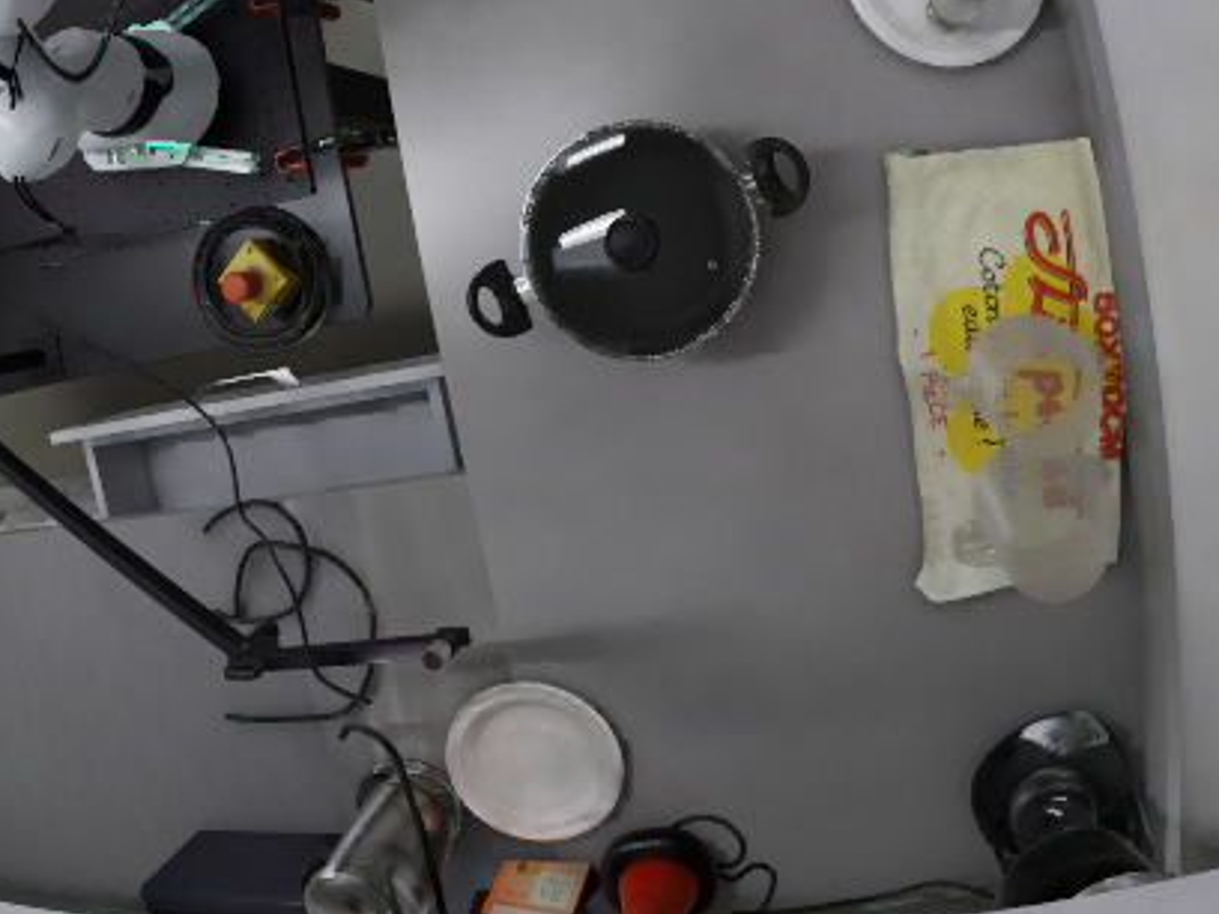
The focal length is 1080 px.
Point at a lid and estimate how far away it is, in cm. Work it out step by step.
Location: (631, 204)
Endpoints: (640, 119), (640, 361)
Span in pixels = 361 − 119 = 242 px
True span ≈ 24.4 cm
Depth = focal length × true span / span in pixels = 1080 × 24.4 / 242 = 108.9 cm
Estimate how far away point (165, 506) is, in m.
1.59
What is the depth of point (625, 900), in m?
1.19
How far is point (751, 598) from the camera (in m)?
1.22
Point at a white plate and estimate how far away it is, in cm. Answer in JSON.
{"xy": [491, 760], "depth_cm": 131.1}
